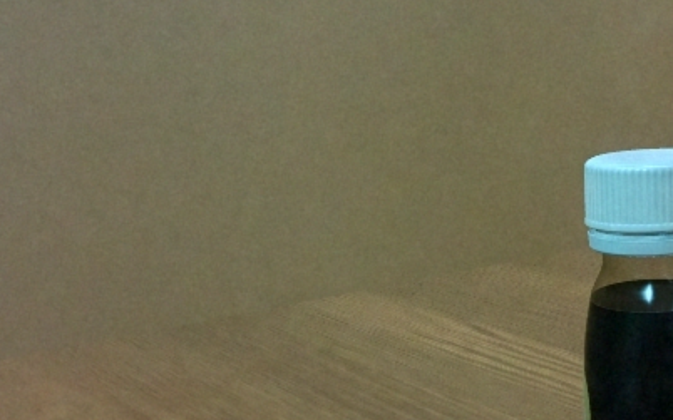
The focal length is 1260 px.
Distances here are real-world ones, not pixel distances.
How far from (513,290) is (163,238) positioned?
182 millimetres

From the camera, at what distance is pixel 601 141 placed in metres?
0.759

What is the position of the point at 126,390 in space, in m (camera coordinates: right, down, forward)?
(-0.088, 0.076, 0.534)

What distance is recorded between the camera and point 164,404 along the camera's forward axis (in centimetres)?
51.0

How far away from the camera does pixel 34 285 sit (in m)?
0.611

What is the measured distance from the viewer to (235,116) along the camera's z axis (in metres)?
0.652

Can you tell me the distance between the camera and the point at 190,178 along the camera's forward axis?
2.110 ft

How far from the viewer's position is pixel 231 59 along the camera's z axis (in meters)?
0.650

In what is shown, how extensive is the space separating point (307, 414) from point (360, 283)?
0.705ft

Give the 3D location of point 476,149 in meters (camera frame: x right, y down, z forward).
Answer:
(0.080, -0.034, 0.719)

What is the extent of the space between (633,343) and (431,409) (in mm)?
207

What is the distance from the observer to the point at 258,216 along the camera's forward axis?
66.1 centimetres

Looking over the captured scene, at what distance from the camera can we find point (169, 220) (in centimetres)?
63.9

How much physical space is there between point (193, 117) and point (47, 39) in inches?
3.13

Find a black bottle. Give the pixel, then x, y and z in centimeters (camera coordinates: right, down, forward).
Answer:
[648, 365], at (6.8, 3.4, 27.0)
